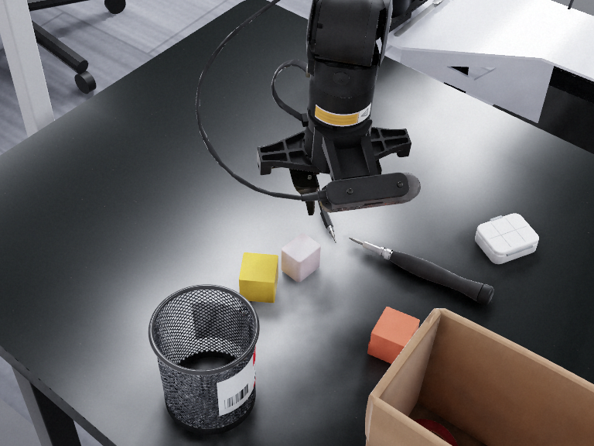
What distance separates the black mesh pen holder seen at x=219, y=396 from the camera in inches? A rough figure will do. Somewhere near 28 inches.
Measure the straight-line distance from the white block seen at x=294, y=256 to the black screwdriver seen at x=477, y=290. Report lengths in inches. A rough figure will do. 7 inches
Pick the nearer of the surface at x=110, y=92 and the black screwdriver seen at x=477, y=290. The black screwdriver seen at x=477, y=290.
is the white block seen at x=294, y=256 closer than 60 inches to the camera Yes.
Depth of the surface at x=236, y=104 from the viewer in inches? A rough figure will do. It's about 42 inches away.
